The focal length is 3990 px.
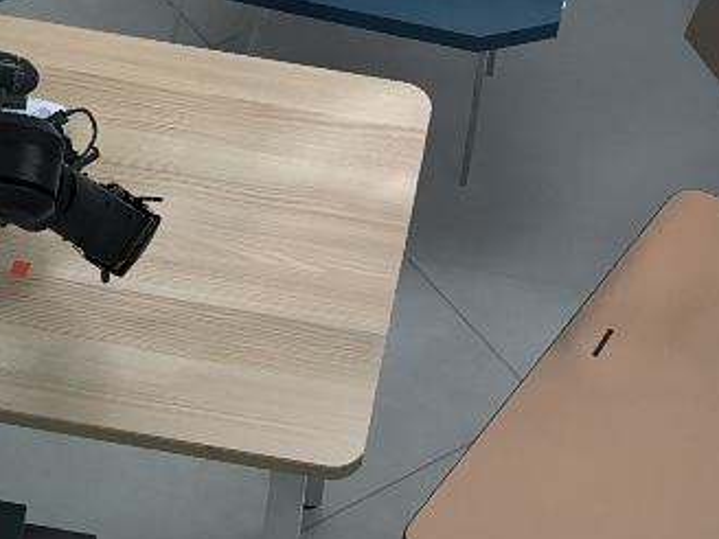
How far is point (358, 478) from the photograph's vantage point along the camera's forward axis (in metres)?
5.36

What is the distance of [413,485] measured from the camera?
5.36m

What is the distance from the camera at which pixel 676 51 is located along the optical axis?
234.25 inches

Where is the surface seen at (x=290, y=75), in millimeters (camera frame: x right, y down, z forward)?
(-83, -233, 4796)

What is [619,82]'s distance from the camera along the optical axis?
19.344ft

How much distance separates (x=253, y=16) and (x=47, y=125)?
1953 mm

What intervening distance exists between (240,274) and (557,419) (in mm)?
410

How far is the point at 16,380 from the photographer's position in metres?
4.44

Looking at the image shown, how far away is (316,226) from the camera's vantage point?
4.64m

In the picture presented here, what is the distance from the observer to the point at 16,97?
447.1 cm

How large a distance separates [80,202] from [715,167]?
75.94 inches

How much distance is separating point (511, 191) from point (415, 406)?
433 mm

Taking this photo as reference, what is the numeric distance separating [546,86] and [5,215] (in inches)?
78.50

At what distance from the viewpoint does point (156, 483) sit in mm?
5320

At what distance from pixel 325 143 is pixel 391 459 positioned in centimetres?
77.7

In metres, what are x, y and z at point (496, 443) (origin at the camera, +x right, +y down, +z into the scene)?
(0.152, 0.193, 4.426)

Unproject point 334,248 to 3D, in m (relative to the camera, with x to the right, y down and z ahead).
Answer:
(-0.029, -0.024, 4.617)

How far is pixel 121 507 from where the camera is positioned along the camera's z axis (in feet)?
17.35
